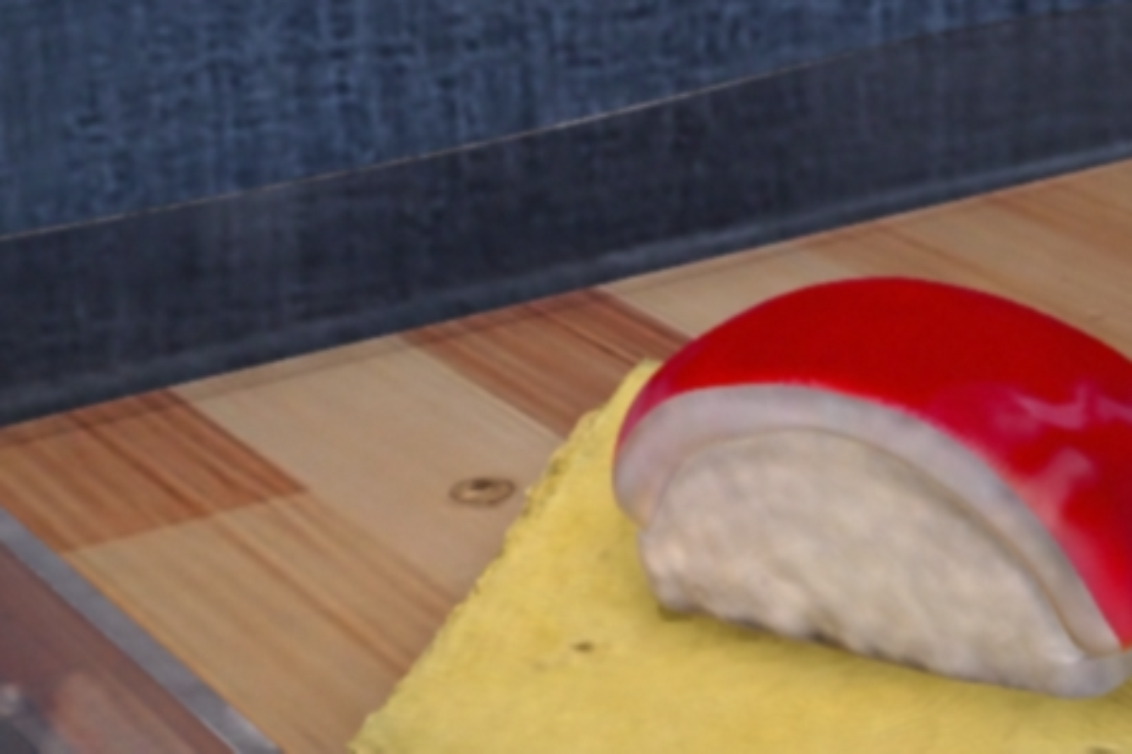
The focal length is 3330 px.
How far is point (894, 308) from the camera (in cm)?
31.9
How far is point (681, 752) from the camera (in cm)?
30.2
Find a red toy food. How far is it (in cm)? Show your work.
Location: (841, 430)
Opposite edges: (883, 662), (973, 289)
Apparent span = sqrt((973 - 883)**2 + (662 - 289)**2) = 384 px
True span ~ 3.7 cm
Depth = focal length * true span / apparent span = 3330 * 3.7 / 384 = 32.1 cm
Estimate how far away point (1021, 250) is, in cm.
45.5
